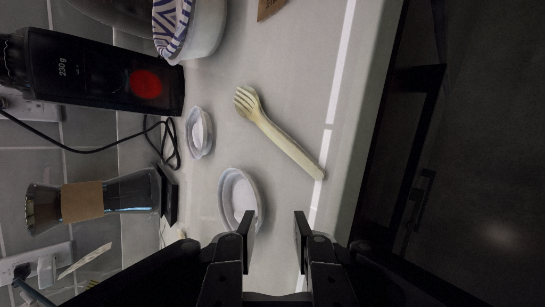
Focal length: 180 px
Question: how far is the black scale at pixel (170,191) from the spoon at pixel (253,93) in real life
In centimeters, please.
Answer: About 35.7 cm

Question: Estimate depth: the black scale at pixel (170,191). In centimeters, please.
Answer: About 43.0 cm

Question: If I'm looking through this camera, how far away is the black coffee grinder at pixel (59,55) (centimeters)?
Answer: About 26.6 cm

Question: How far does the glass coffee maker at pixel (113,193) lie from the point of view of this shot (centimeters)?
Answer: About 41.8 cm

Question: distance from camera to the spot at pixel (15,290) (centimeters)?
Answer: About 42.8 cm

